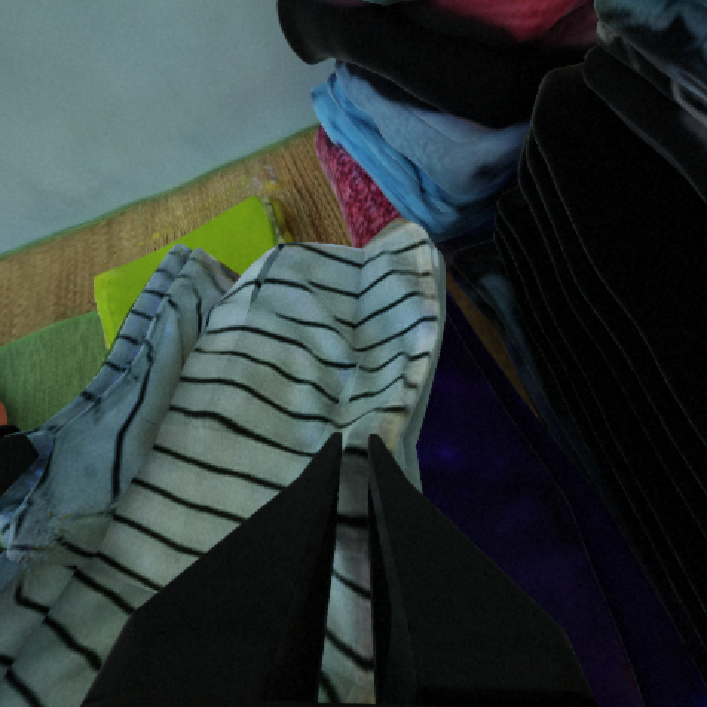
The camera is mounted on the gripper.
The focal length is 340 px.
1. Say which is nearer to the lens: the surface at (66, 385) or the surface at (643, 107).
surface at (643, 107)
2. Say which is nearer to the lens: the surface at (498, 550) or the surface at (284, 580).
surface at (284, 580)
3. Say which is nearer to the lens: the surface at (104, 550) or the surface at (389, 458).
surface at (389, 458)
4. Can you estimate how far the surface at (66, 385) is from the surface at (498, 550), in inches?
21.6
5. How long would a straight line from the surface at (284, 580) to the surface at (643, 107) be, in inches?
9.4
